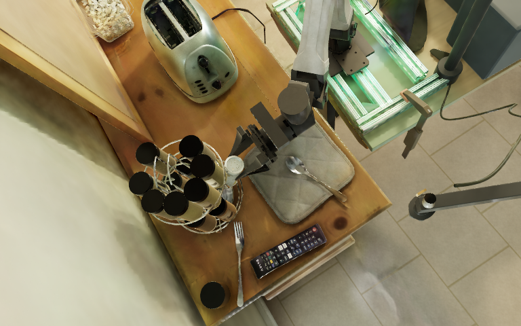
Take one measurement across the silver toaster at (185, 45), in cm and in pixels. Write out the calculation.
True size ≈ 16.2 cm
Opposite edges: (159, 62), (216, 27)
Size in the image = √((216 - 159)² + (62 - 27)²) = 67 px
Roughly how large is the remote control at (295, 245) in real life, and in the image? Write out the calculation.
True size ≈ 17.2 cm
Opposite edges: (253, 269), (322, 231)
Size in the image = √((322 - 253)² + (269 - 231)²) = 79 px
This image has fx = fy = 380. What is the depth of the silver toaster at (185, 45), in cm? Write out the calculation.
Depth = focal length × true size / size in the image = 380 × 16.2 / 67 = 91.9 cm
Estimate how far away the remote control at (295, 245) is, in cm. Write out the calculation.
Depth = focal length × true size / size in the image = 380 × 17.2 / 79 = 82.7 cm
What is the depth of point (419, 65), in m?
1.04
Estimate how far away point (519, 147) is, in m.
1.69
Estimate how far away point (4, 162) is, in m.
0.55
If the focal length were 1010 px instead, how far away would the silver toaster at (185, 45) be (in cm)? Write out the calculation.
Depth = focal length × true size / size in the image = 1010 × 16.2 / 67 = 244.2 cm
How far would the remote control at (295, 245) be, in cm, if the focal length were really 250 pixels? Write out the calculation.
Depth = focal length × true size / size in the image = 250 × 17.2 / 79 = 54.4 cm
